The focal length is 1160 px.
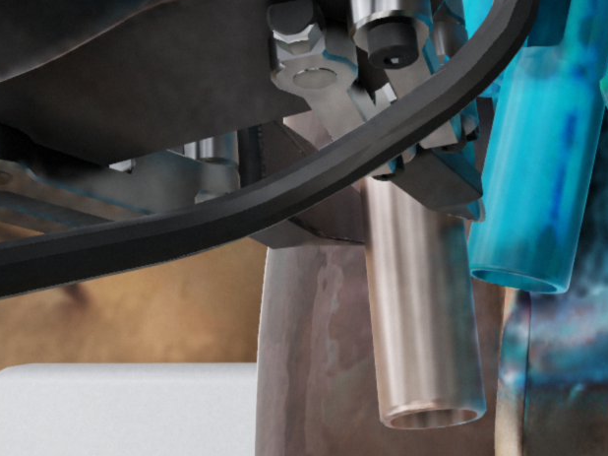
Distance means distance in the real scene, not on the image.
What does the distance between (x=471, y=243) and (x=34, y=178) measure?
167 mm

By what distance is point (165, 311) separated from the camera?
1.148 m

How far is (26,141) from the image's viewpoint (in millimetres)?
168

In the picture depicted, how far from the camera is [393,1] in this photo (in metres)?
0.133

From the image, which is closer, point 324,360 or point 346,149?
point 346,149

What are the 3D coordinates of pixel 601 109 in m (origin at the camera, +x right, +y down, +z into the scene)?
(0.082, -0.033, 0.317)

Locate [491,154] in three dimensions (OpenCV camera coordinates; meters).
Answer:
(0.051, -0.020, 0.318)

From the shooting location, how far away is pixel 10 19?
0.121 meters

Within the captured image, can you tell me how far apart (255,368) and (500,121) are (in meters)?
0.504

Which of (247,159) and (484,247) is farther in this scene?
(484,247)

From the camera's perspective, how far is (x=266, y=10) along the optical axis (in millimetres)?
142

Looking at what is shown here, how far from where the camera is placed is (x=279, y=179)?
4.77 inches

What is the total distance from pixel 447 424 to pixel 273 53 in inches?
4.56

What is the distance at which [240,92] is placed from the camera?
162mm

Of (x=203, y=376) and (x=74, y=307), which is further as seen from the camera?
(x=74, y=307)

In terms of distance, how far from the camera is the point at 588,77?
12.32 inches

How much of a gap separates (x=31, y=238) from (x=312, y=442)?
0.856 feet
